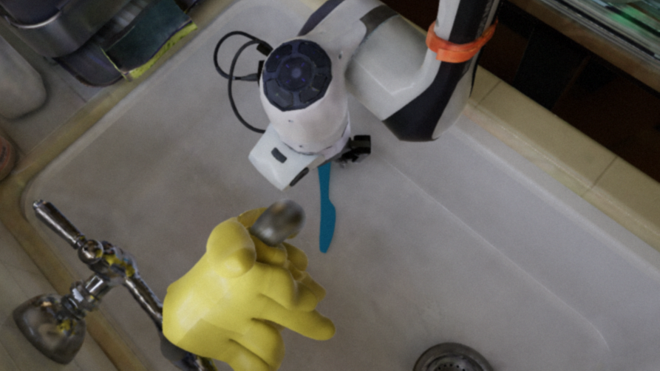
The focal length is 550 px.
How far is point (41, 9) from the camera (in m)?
0.671
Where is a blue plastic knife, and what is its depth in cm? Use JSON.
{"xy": [327, 212], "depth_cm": 83.4}
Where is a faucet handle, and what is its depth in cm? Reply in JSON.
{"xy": [46, 208], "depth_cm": 48.3}
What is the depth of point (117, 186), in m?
0.855
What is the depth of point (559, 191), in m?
0.645
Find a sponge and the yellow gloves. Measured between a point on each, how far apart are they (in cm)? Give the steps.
Sponge: at (168, 18), depth ≈ 71.7 cm
Yellow gloves: at (209, 321), depth ≈ 43.1 cm
Gap in the image plane ≈ 32.5 cm
Depth gap = 71.7 - 43.1 = 28.6 cm
Total distance = √(gap in the image plane² + depth gap²) = √(32.5² + 28.6²) = 43.3 cm
